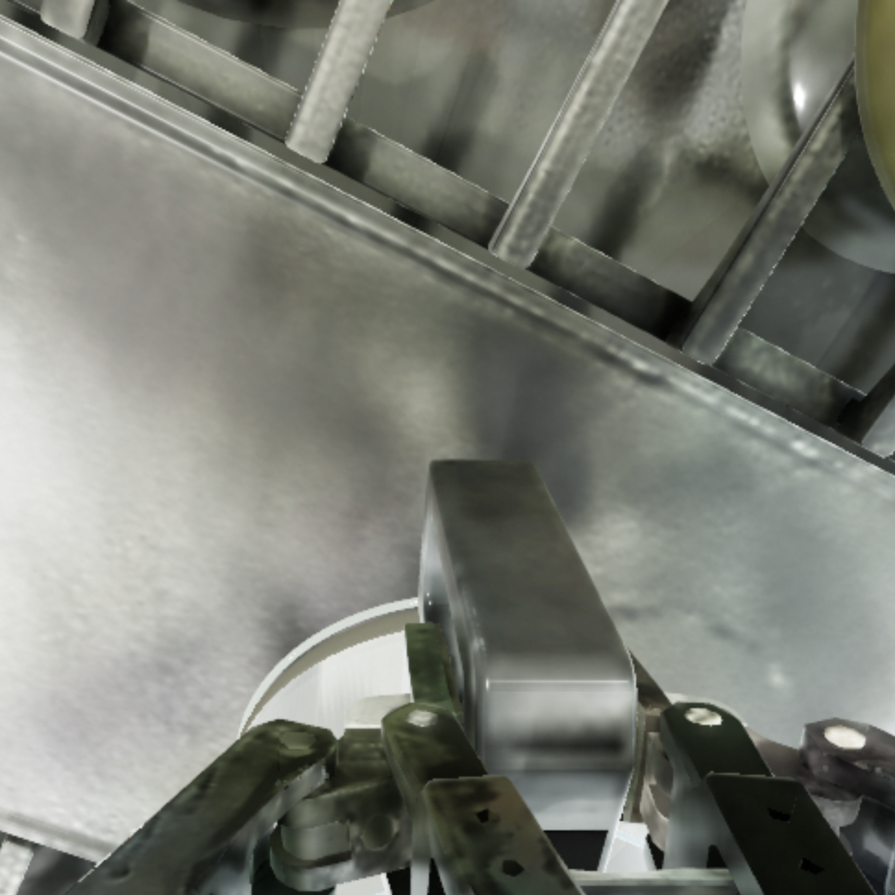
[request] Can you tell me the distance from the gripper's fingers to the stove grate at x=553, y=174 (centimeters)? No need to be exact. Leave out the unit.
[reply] 12
